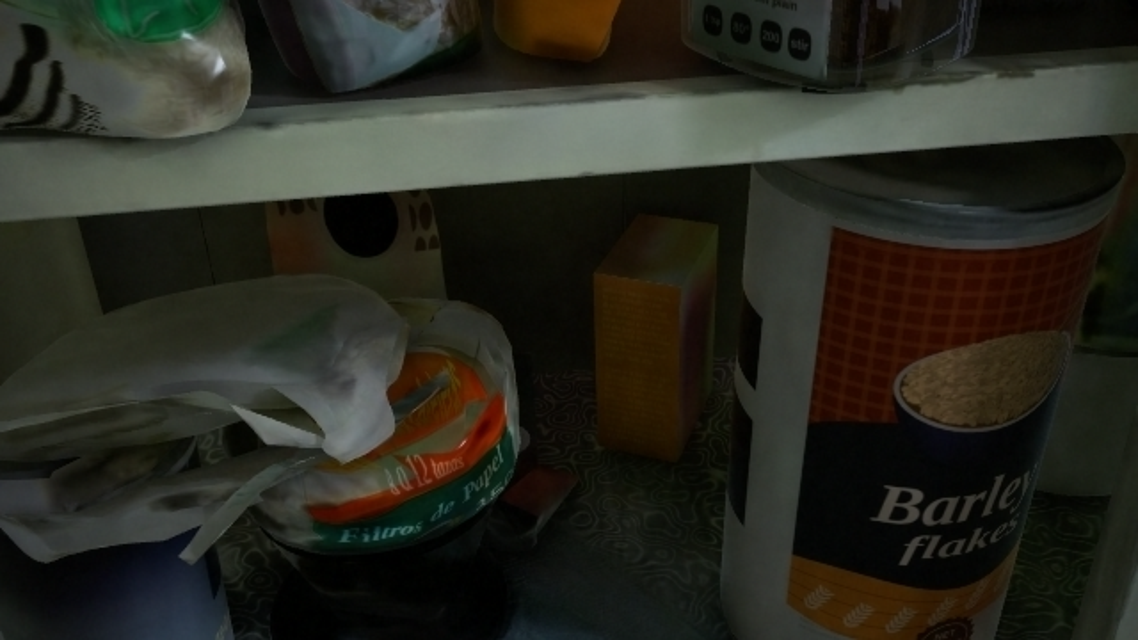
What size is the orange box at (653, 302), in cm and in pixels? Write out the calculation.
Physical size ≈ 13.9 cm
Edges: (648, 456), (657, 215)
Apparent size = √((657 − 648)² + (456 − 215)²) = 241 px
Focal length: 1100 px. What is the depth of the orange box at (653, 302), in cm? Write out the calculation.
Distance = focal length × physical size ÷ apparent size = 1100 × 13.9 ÷ 241 = 63.4 cm
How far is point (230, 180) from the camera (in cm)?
30.0
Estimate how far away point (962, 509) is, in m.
0.415
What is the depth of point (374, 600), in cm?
49.3
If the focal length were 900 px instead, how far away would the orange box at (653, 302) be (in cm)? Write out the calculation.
Distance = focal length × physical size ÷ apparent size = 900 × 13.9 ÷ 241 = 51.9 cm
